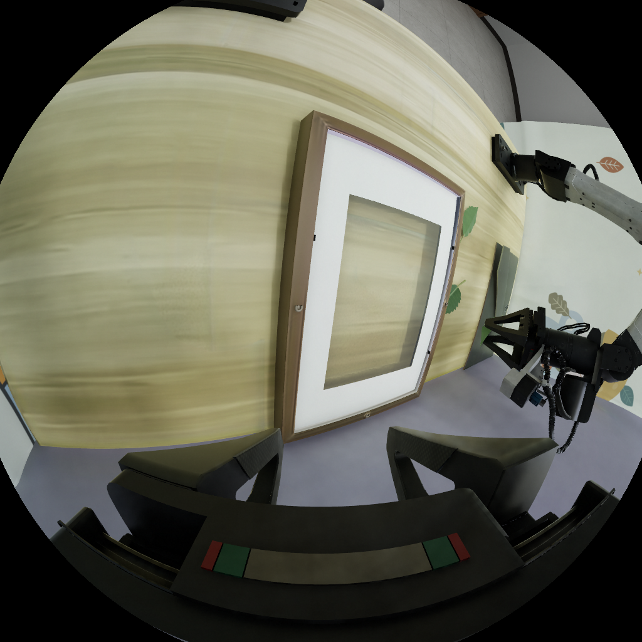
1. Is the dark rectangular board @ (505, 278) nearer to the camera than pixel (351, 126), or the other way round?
pixel (351, 126)
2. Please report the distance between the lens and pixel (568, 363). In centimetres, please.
roughly 21.2 cm
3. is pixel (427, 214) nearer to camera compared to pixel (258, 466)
no
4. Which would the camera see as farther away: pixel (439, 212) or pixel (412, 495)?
pixel (439, 212)
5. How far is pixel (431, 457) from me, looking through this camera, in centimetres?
roughly 6.0 cm
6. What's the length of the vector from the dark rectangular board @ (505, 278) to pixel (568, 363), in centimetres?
roughly 29.2 cm
